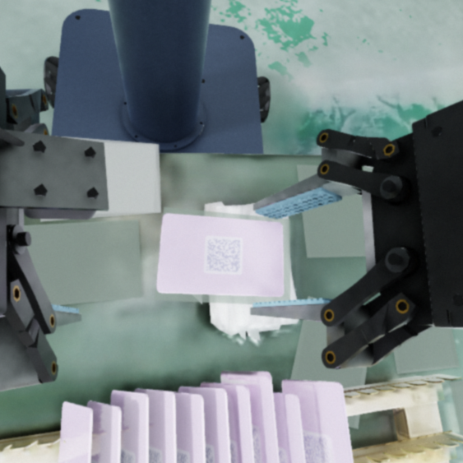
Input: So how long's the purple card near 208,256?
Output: 85 mm
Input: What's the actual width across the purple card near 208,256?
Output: 54 mm
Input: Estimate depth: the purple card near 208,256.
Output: 243 mm
